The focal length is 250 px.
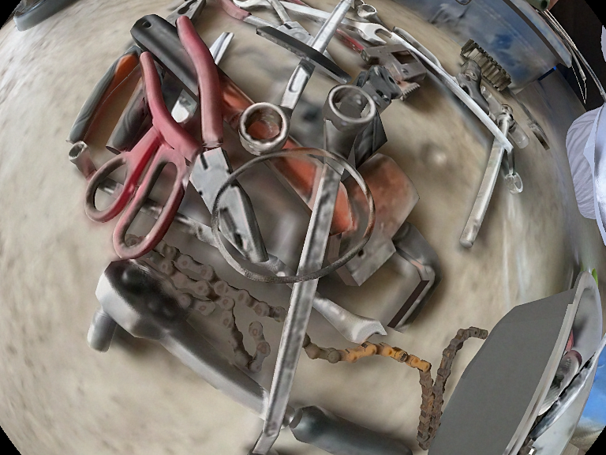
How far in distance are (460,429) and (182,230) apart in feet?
0.78

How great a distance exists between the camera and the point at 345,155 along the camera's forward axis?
0.12 m

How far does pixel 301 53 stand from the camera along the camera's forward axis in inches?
5.56

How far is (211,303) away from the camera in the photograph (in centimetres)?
13.3

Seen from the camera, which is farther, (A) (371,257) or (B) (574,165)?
(B) (574,165)

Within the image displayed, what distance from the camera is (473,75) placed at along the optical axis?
19.7cm

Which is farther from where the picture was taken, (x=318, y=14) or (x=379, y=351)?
(x=318, y=14)

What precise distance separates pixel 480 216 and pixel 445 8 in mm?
284

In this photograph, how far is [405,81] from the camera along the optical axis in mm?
184

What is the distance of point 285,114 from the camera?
0.12 m

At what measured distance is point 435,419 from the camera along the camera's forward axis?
141mm

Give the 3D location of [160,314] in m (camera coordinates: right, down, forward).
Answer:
(-0.075, 0.046, 0.110)

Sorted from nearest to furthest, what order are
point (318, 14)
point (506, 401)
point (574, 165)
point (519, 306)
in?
point (506, 401)
point (519, 306)
point (318, 14)
point (574, 165)

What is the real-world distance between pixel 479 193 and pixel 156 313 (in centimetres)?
25.0

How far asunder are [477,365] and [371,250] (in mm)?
138

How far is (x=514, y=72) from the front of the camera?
0.21 m

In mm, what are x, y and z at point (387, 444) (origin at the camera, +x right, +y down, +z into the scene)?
(59, 151, 120)
